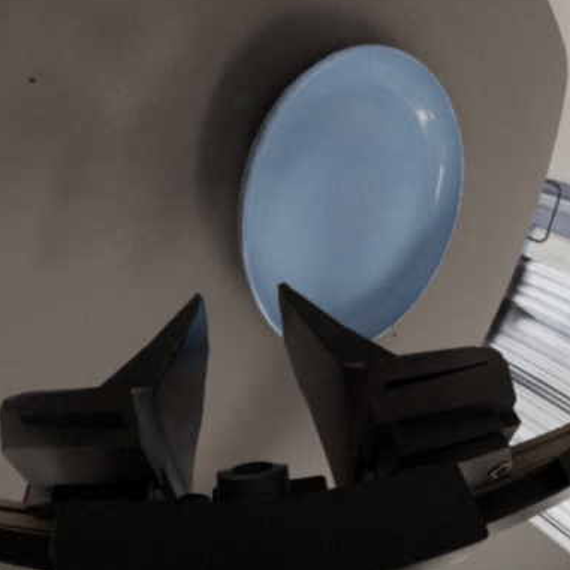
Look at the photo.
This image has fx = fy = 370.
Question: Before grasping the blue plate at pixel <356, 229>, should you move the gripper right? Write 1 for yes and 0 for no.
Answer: 1

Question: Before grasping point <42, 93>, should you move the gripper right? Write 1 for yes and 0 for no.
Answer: 0

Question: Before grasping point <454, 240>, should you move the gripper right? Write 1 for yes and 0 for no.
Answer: 1

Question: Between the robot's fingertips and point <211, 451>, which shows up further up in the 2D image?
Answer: the robot's fingertips

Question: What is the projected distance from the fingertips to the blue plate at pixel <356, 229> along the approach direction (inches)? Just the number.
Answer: 4.2

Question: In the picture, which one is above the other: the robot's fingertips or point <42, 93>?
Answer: point <42, 93>

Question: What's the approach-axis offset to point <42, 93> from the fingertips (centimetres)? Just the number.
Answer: 3.8

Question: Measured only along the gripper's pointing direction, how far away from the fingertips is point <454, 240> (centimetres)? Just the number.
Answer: 17.6

